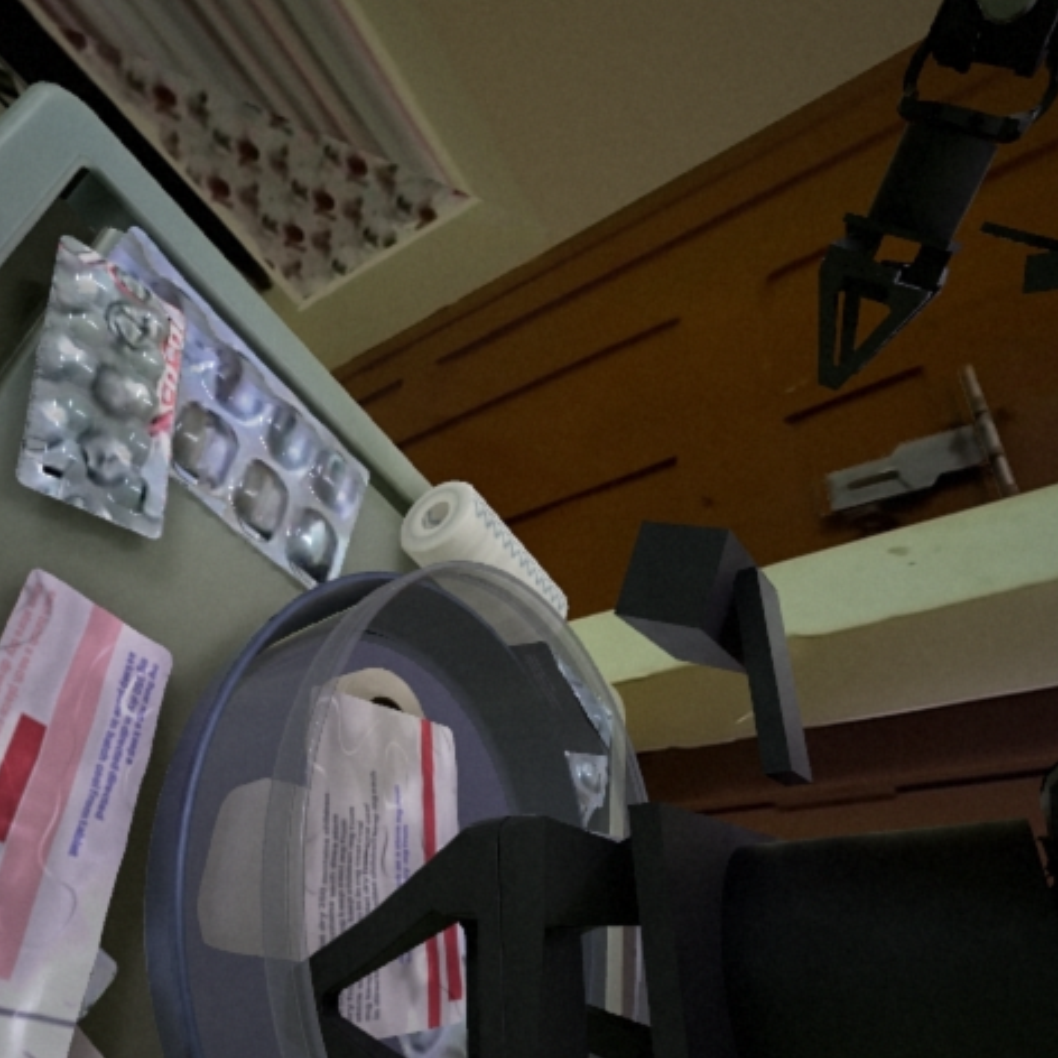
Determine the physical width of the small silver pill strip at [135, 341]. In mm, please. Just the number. 39
